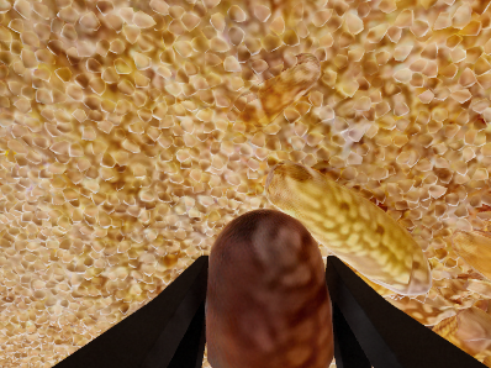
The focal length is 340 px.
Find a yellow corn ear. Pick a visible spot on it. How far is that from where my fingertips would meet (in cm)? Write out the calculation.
Where the fingertips would meet: pixel (267, 270), depth ≈ 11.5 cm
Yellow corn ear: pixel (339, 209), depth ≈ 15.8 cm
Forward = object depth − fingertip depth = 15.8 − 11.5 = 4.3 cm
Right of the fingertips ≈ 3.6 cm
Down from the fingertips ≈ -1.5 cm
Total distance = √(forward² + right² + down²) = √(4.3² + 3.6² + (-1.5)²) = 5.8 cm
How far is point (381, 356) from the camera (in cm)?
6.4
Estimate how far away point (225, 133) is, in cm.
17.4
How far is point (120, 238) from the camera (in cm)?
19.8
